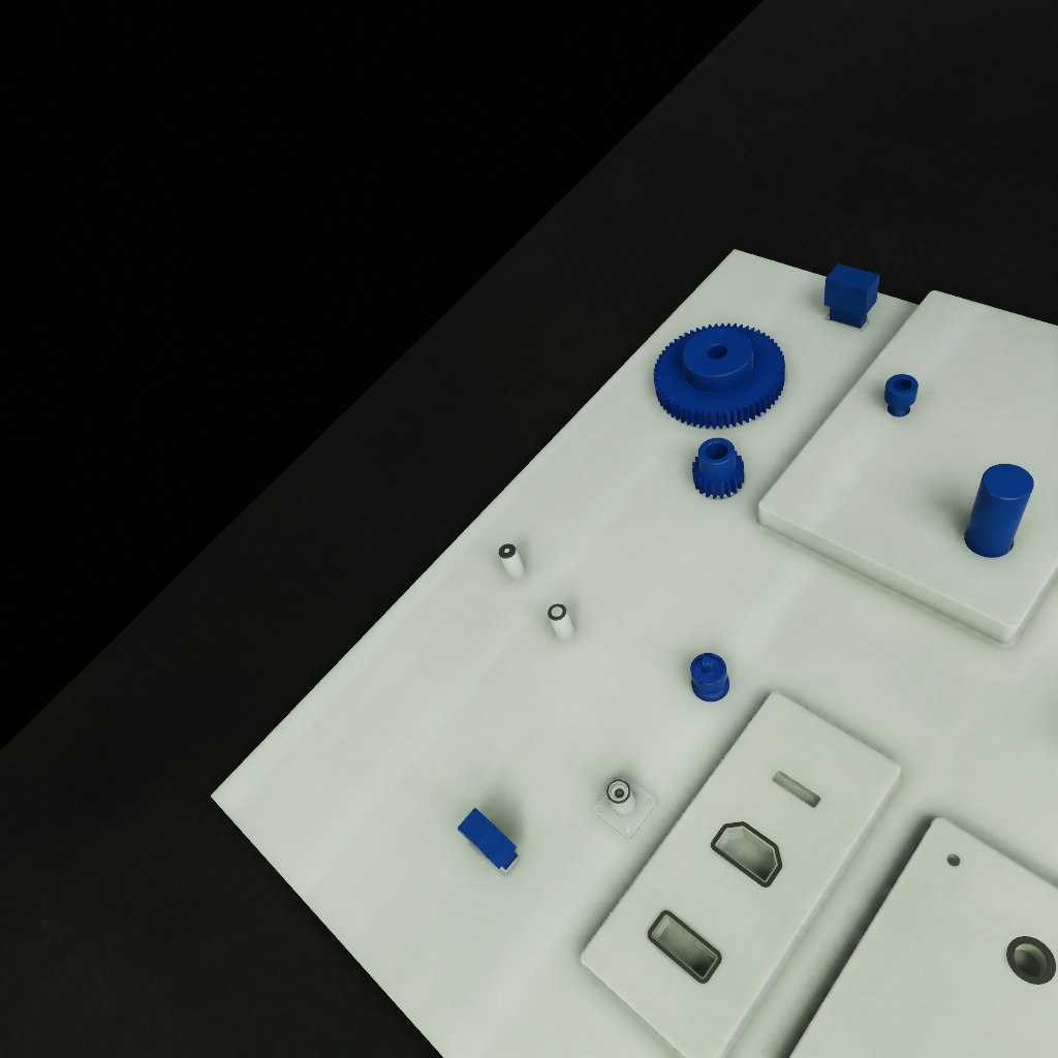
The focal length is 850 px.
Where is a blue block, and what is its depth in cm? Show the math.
Location: (852, 303)
Edge pixels: (842, 323), (856, 268)
Span in pixels = sqrt((856 - 842)^2 + (323 - 268)^2) = 57 px
Actual span ≈ 2.8 cm
Distance from the camera = focal length * actual span / span in pixels = 850 * 2.8 / 57 = 41.8 cm
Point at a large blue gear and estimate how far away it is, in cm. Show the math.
Location: (748, 380)
Edge pixels: (654, 376), (784, 376)
Span in pixels = 784 - 654 = 130 px
Actual span ≈ 6.1 cm
Distance from the camera = focal length * actual span / span in pixels = 850 * 6.1 / 130 = 39.9 cm
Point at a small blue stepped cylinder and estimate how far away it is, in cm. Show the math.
Location: (705, 677)
Edge pixels: (708, 653), (711, 701)
Span in pixels = sqrt((711 - 708)^2 + (701 - 653)^2) = 48 px
Actual span ≈ 1.9 cm
Distance from the camera = focal length * actual span / span in pixels = 850 * 1.9 / 48 = 33.6 cm
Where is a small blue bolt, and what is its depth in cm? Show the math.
Location: (894, 391)
Edge pixels: (896, 416), (903, 374)
Span in pixels = sqrt((903 - 896)^2 + (416 - 374)^2) = 43 px
Actual span ≈ 1.8 cm
Distance from the camera = focal length * actual span / span in pixels = 850 * 1.8 / 43 = 35.6 cm
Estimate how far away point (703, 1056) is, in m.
0.25
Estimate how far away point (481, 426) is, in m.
0.45
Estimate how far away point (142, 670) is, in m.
0.41
